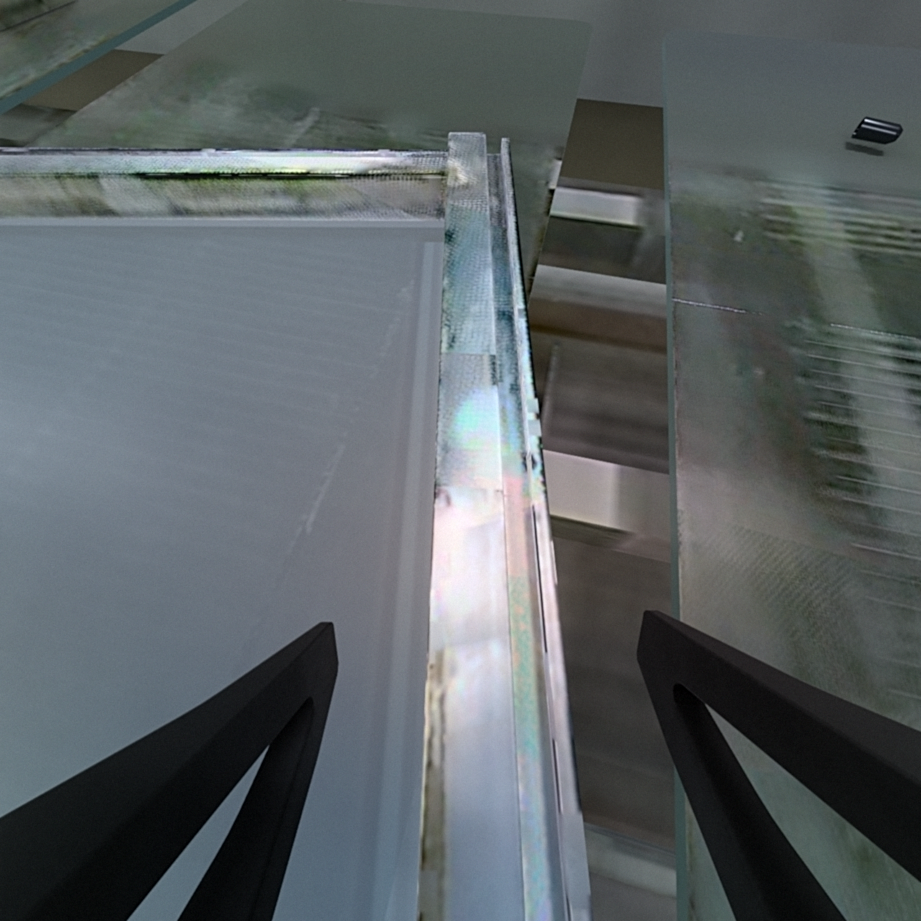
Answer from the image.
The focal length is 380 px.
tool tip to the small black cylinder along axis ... 262mm.
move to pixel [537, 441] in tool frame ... Right 22mm, up 31mm, forward 61mm.
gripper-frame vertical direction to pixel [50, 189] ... Up.
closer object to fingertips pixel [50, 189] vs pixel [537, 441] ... Pixel [537, 441].
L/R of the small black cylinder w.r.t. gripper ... Right.
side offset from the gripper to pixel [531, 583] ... Right 17mm.
